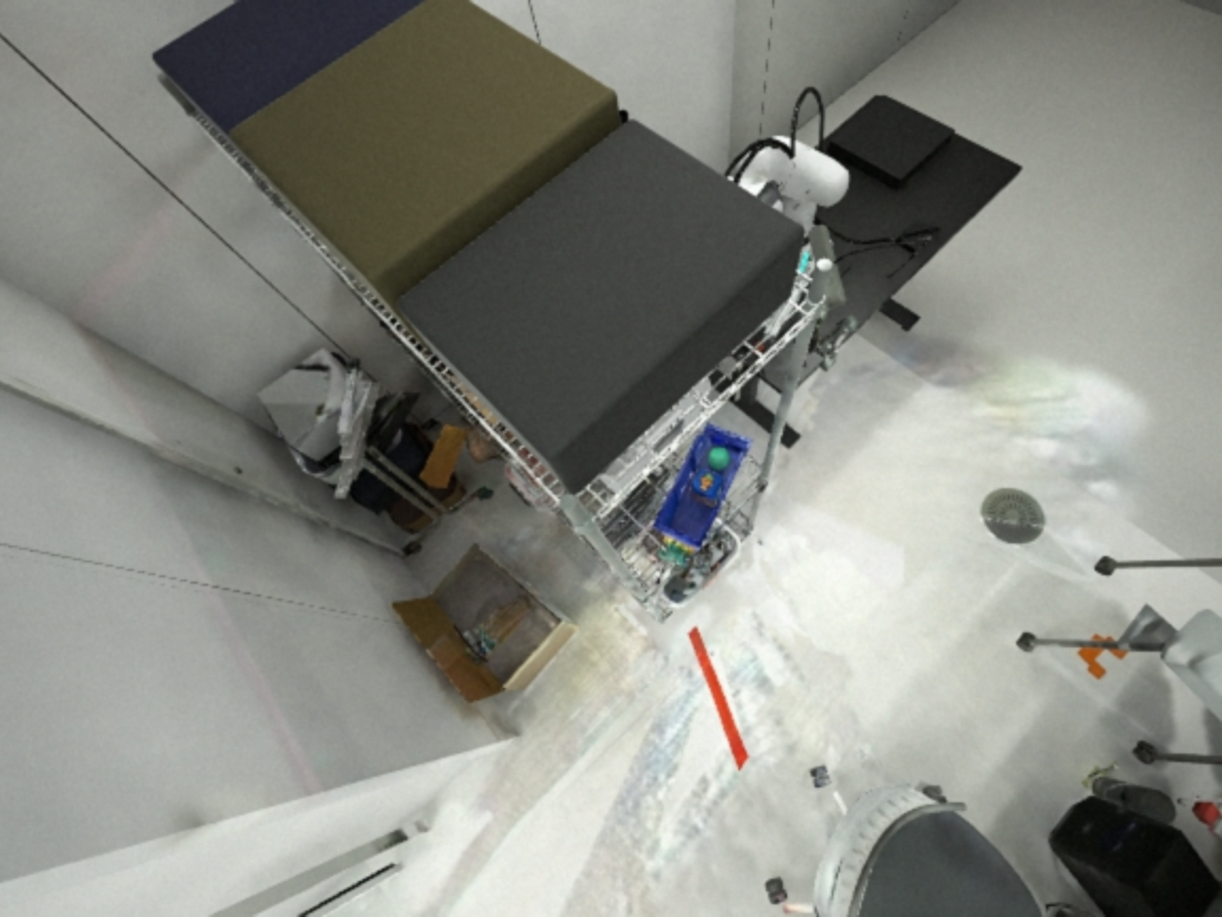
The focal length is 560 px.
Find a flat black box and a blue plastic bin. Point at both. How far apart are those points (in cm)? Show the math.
Flat black box: pixel (879, 132), depth ≈ 197.1 cm
Blue plastic bin: pixel (675, 510), depth ≈ 162.5 cm
Difference across the image ≈ 149.4 cm
Depth difference = 197.1 - 162.5 = 34.6 cm
Total distance = √(difference across the image² + depth difference²) = √(149.4² + 34.6²) = 153.4 cm
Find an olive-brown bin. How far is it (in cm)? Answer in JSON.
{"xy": [355, 160], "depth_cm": 84.2}
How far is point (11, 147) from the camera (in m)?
1.168
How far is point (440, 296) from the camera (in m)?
0.777
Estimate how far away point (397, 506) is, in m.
2.314
